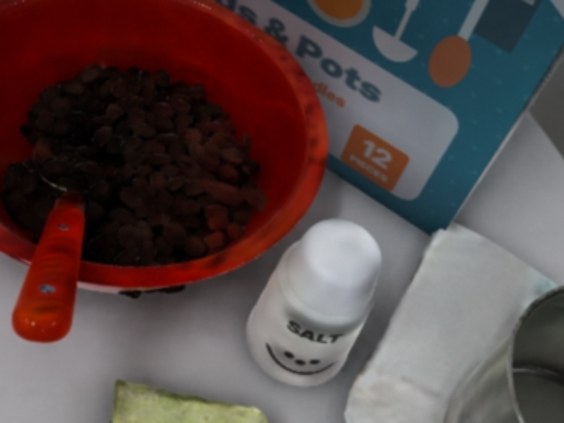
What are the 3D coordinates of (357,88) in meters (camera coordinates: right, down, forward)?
(0.033, -0.055, 0.376)

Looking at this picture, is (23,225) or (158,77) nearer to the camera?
(23,225)

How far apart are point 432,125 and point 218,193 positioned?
0.319 feet

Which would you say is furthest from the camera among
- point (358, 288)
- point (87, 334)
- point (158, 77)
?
point (158, 77)

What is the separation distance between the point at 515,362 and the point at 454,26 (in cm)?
14.4

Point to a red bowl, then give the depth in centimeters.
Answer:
(0, 35), 36.1 centimeters

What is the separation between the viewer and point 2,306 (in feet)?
1.112

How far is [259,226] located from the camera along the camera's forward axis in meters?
0.342

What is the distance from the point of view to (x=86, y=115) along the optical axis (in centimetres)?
38.7

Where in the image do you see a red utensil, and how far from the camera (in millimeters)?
[33,321], 231 millimeters

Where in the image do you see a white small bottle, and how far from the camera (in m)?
(304, 327), 0.316 m

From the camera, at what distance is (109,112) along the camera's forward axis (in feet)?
1.241

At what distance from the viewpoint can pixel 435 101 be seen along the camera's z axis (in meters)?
0.358

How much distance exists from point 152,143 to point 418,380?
15.4cm

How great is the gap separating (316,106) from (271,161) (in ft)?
0.106

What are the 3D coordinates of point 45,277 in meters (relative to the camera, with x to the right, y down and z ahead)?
(-0.071, 0.020, 0.251)

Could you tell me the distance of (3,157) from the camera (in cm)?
36.8

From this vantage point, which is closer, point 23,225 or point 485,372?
point 485,372

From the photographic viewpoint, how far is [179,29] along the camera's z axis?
1.295 ft

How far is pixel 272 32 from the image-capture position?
38.2 centimetres
